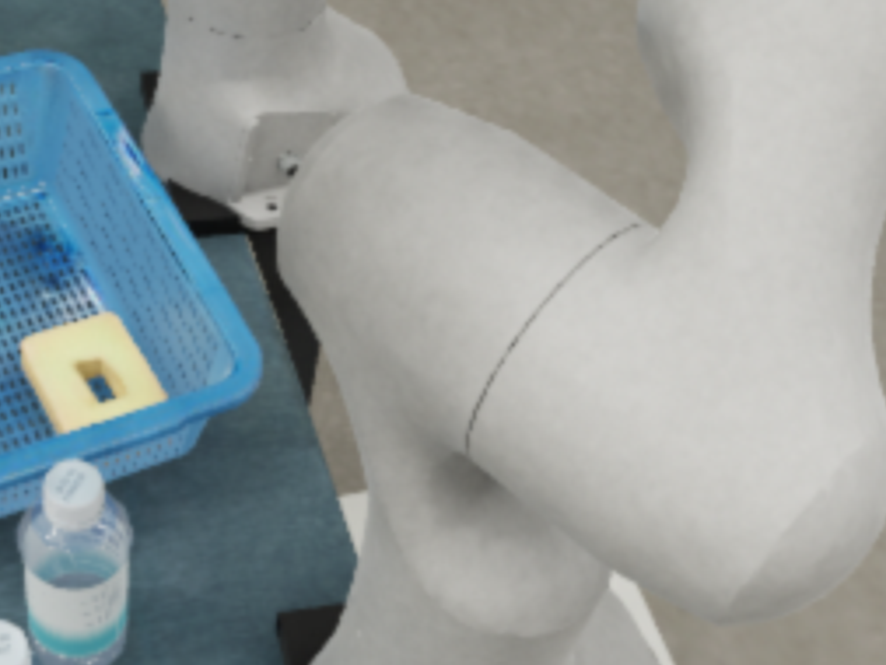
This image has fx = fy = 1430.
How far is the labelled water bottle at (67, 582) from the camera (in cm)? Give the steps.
Real size ≈ 5.2 cm
Opposite edges: (25, 582), (125, 582)
Size in the image = 125 - 25 = 100 px
Depth = focal length * real size / size in the image = 1430 * 5.2 / 100 = 74.4 cm
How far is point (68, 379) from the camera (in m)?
0.925
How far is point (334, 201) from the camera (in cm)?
53.4
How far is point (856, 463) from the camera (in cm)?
46.4
